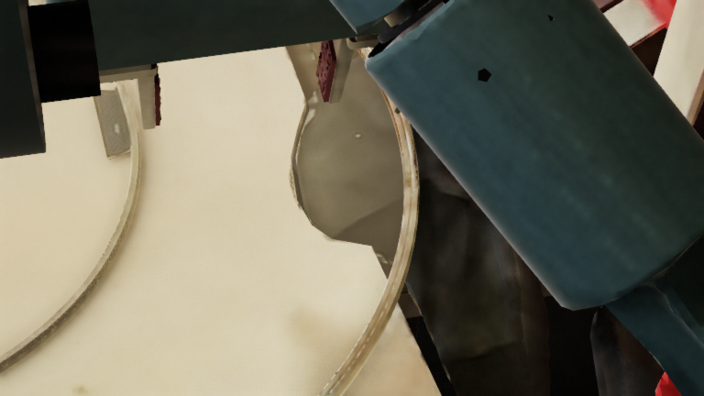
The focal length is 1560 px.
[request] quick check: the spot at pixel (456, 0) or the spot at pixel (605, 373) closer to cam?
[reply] spot at pixel (456, 0)
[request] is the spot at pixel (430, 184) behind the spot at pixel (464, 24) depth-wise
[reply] yes
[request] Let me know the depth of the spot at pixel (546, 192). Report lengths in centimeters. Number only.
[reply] 40.3
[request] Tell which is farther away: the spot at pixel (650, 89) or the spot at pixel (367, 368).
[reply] spot at pixel (367, 368)
